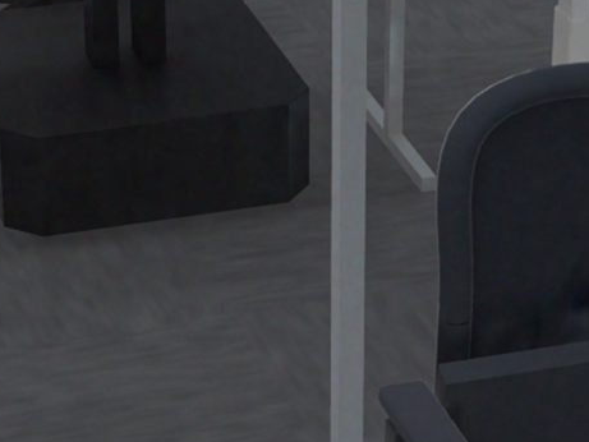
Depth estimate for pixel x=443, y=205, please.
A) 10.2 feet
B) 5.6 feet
A) 10.2 feet

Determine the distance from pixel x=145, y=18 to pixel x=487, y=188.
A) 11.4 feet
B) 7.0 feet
B) 7.0 feet

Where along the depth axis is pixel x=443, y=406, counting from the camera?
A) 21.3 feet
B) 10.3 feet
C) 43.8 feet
B) 10.3 feet

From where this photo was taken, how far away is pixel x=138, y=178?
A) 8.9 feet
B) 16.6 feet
B) 16.6 feet

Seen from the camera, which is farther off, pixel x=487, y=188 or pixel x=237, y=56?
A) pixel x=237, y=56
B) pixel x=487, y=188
A) pixel x=237, y=56

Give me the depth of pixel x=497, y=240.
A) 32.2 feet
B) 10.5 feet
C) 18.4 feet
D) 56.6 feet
B) 10.5 feet

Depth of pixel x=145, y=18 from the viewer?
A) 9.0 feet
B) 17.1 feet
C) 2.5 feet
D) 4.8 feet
B) 17.1 feet

